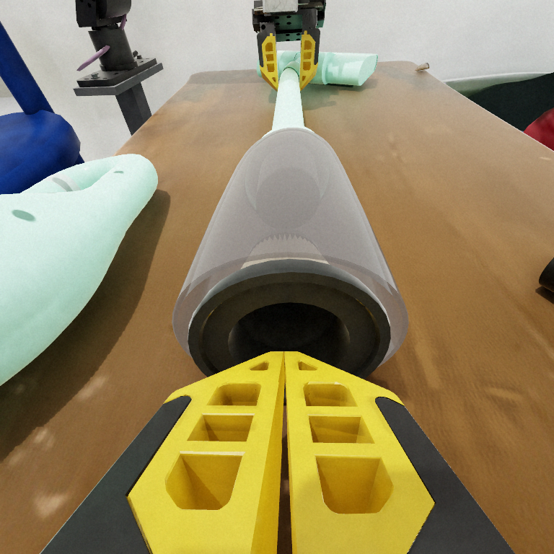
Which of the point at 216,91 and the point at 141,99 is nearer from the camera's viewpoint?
the point at 216,91

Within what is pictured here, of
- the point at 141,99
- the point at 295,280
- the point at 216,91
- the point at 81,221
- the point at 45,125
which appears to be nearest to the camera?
the point at 295,280

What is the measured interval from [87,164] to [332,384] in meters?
0.269

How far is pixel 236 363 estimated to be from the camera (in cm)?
10.7

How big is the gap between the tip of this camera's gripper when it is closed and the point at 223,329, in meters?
0.024

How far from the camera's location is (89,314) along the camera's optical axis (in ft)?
0.539

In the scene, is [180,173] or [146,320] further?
[180,173]

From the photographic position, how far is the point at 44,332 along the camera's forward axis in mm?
122

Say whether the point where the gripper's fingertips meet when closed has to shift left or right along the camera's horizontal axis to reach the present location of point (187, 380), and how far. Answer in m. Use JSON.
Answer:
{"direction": "left", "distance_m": 0.046}

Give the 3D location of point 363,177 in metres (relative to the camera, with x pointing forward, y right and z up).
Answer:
(0.262, 0.081, 0.093)

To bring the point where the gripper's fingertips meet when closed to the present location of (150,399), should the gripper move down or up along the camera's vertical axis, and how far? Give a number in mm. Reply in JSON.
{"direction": "down", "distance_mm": 27}

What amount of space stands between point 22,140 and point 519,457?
588 mm

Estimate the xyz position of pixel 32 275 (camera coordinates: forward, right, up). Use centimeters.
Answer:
(11.4, -10.0, 0.0)

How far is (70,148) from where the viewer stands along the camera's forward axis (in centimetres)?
43.8

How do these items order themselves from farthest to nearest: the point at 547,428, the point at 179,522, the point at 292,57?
the point at 292,57, the point at 547,428, the point at 179,522

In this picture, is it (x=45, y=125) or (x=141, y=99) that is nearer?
(x=45, y=125)

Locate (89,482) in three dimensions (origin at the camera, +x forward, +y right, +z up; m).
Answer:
(0.108, -0.072, -0.079)

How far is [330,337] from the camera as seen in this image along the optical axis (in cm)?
11.7

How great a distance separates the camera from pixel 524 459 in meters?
0.106

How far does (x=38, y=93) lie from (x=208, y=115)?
28.8 centimetres

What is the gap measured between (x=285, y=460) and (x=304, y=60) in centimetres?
48.1

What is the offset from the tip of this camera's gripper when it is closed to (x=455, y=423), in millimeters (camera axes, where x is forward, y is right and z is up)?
(21, 71, -31)

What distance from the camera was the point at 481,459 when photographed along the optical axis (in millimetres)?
107

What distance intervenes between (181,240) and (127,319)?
2.84 inches

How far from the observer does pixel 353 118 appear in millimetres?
373

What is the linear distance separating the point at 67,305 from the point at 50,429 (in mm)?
54

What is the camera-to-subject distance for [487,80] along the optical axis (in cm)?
65.3
